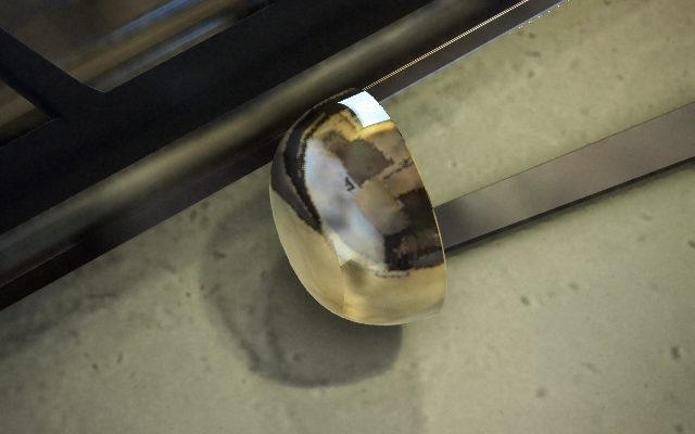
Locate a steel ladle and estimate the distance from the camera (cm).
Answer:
[353, 267], 44.8 cm

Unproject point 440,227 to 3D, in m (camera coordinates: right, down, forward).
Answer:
(0.024, 0.003, 0.500)

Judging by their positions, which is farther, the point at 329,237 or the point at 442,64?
the point at 442,64

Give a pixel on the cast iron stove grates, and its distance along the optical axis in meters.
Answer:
[93, 137], 0.465 meters

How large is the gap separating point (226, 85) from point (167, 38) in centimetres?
3.3

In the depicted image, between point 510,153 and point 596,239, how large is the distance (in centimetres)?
3.3

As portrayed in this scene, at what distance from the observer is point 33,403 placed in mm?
481

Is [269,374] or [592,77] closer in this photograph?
[269,374]

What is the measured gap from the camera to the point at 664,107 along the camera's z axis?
0.523 metres

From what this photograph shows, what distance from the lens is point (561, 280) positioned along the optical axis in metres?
0.500

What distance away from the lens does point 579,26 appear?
0.533m

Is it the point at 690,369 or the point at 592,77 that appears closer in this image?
the point at 690,369

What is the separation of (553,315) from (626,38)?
86 millimetres

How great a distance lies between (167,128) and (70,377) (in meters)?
0.068

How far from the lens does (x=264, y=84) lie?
486mm

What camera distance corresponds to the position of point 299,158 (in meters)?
0.453

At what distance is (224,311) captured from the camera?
0.493 metres

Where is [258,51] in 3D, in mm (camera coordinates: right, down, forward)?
(-22, -41, 478)

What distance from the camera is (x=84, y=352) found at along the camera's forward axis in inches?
19.20
